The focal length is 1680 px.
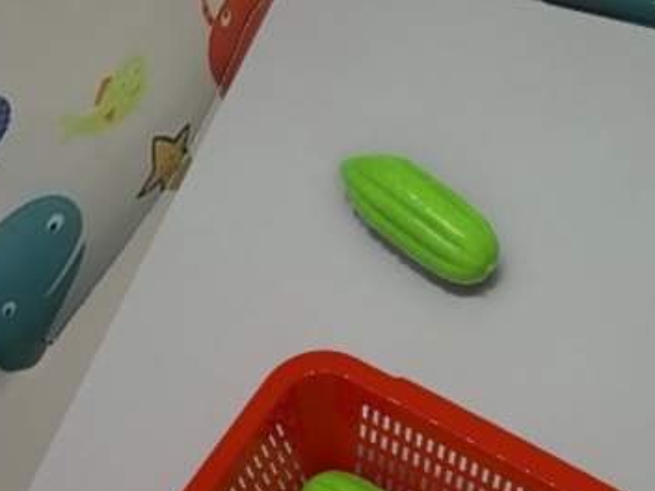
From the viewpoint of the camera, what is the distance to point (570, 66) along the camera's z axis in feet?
3.833

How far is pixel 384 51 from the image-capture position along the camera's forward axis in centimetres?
118.7

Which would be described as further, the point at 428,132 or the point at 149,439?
the point at 428,132

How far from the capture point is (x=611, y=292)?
1064mm

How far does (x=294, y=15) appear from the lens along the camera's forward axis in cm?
121.1

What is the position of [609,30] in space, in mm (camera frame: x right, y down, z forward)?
(200, -152, 1184)

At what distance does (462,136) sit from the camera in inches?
44.90

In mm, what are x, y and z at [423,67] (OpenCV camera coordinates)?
(67, -125, 1176)

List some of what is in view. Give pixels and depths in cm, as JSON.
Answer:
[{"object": "red plastic basket", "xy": [313, 385], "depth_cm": 92.9}, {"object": "green bitter melon", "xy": [460, 255], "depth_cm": 104.1}]

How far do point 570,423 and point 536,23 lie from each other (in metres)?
0.319

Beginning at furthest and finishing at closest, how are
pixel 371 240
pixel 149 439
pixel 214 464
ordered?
pixel 371 240 > pixel 149 439 > pixel 214 464

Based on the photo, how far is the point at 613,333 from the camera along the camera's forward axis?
3.436 feet

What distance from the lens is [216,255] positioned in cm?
110.0

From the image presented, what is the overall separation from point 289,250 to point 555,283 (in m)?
0.174

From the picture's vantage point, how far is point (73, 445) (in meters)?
1.031

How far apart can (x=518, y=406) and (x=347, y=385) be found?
5.78 inches

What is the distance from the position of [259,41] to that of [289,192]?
0.135 meters
